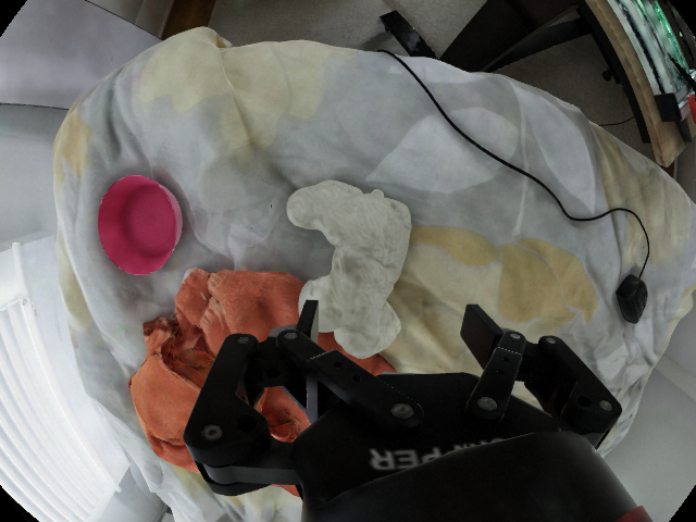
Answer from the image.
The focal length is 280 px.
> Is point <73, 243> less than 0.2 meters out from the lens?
No
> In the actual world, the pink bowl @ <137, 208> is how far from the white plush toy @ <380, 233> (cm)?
About 31.4 centimeters apart.
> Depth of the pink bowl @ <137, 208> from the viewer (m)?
Looks like 0.300 meters.
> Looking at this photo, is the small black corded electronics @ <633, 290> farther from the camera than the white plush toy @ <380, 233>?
Yes
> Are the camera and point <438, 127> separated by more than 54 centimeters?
No
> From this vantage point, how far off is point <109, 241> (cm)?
About 27.2 centimeters from the camera.
